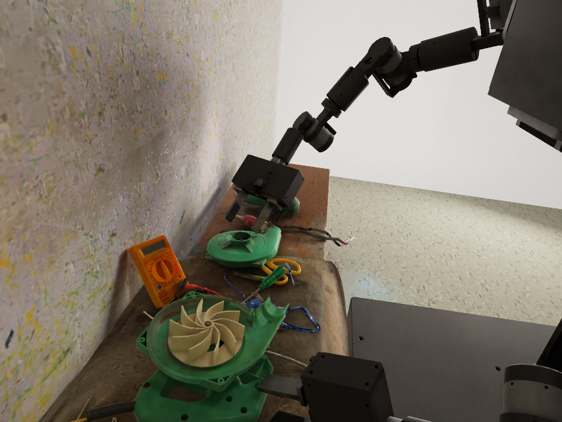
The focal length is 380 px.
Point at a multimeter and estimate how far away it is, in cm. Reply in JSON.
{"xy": [159, 276], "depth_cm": 70.4}
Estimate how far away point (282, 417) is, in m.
0.507
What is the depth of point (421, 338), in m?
0.897
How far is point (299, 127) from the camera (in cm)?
94.3
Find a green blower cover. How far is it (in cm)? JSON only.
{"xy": [250, 247], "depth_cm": 86.5}
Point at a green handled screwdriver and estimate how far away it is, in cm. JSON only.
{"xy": [275, 274], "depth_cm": 79.8}
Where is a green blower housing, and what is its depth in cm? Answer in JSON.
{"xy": [231, 347], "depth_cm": 51.7}
